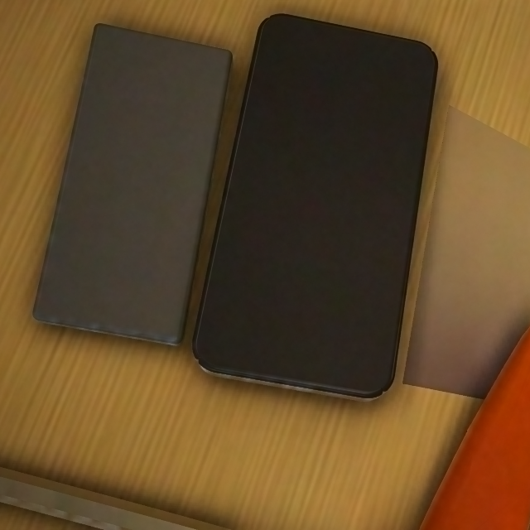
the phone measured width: 2.3 inches.
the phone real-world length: 4.6 inches.
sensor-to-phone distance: 10.2 inches.
